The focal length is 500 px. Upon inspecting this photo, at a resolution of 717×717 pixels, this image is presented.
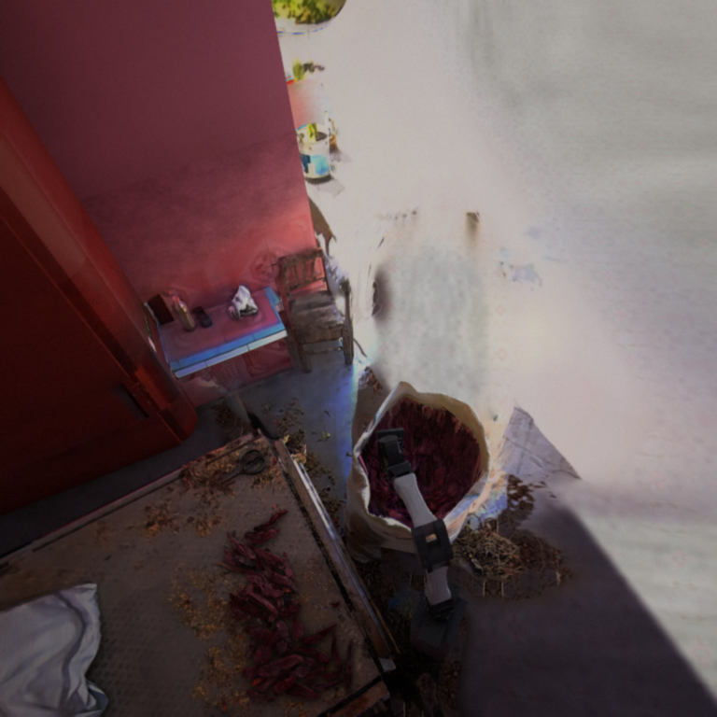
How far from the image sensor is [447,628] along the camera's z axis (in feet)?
5.146

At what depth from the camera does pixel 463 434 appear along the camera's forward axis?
194.3 cm

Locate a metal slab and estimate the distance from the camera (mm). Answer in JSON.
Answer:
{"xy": [355, 590], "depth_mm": 1665}

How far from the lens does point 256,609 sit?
162.7 cm

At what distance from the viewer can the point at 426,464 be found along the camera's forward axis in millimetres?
1921

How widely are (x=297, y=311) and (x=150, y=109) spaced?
1.248 m

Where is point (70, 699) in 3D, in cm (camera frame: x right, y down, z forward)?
(-85.3, 101.1, 147.2)

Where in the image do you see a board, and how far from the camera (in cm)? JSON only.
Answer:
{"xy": [378, 689], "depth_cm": 149.7}

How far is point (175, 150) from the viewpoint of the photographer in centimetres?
207.6

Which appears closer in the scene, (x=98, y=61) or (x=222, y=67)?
(x=98, y=61)

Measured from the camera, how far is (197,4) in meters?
1.752

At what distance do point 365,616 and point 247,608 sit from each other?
0.386 metres

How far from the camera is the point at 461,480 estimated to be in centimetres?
185.6

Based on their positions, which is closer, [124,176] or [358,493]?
[358,493]

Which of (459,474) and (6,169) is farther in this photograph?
(459,474)

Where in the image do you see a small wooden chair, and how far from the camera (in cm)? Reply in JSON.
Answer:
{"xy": [326, 324], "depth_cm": 278.5}

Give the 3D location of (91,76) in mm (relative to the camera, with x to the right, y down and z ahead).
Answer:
(-949, -1002, 1762)

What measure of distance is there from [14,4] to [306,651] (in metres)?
2.208

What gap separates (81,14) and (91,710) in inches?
86.12

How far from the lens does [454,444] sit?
1.879m
